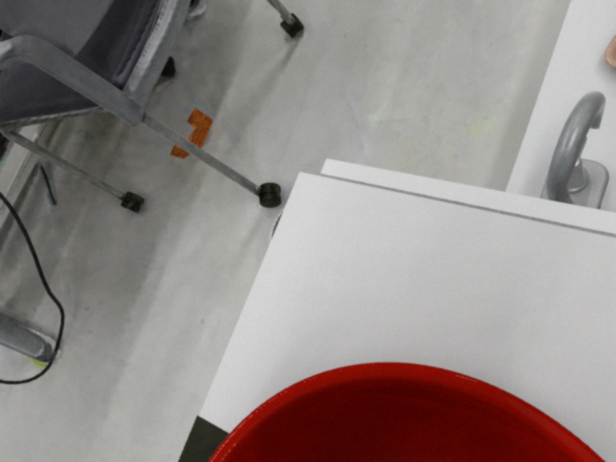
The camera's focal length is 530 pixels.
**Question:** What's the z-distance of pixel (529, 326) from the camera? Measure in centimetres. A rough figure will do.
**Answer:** 20 centimetres, roughly.

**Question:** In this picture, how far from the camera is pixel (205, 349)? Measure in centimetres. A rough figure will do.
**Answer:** Approximately 125 centimetres.

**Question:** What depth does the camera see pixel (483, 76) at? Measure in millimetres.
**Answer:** 1170 millimetres, roughly.

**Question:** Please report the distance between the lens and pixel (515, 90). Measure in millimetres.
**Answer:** Its depth is about 1126 millimetres.

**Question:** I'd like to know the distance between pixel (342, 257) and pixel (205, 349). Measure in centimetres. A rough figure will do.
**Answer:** Around 107 centimetres, point to point.

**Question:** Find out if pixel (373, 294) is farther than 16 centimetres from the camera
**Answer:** Yes

